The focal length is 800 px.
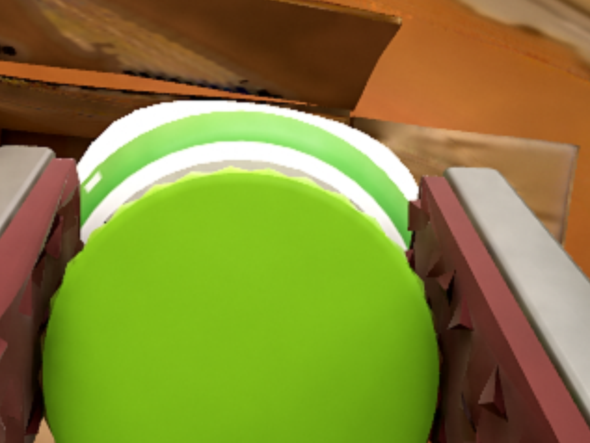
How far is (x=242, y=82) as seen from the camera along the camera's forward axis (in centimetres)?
33.0

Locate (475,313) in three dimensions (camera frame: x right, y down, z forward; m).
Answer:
(0.012, 0.006, 0.055)

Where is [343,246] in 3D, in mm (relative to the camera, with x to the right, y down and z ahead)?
(4, 2, 60)

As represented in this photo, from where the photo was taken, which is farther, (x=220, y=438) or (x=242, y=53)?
(x=242, y=53)

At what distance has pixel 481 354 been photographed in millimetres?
53

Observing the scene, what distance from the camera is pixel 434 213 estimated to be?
6.9 centimetres

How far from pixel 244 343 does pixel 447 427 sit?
1.6 centimetres

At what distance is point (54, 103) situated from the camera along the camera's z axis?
14.38 inches

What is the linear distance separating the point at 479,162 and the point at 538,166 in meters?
0.022

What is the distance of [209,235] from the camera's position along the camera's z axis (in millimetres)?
60

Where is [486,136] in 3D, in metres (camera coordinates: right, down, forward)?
(0.071, -0.032, 0.306)

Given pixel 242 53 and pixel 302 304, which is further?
pixel 242 53

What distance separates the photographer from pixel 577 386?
0.046 meters

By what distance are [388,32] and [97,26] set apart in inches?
4.35

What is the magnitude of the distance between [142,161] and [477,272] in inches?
1.62

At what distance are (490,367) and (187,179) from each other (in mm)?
25

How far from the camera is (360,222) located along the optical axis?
0.199ft

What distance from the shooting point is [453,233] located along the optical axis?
6.3 cm

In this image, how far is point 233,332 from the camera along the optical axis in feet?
0.196

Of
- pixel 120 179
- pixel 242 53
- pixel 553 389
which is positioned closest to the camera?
pixel 553 389

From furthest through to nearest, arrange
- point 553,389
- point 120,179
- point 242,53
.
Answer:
point 242,53 → point 120,179 → point 553,389

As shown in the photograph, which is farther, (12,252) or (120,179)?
(120,179)
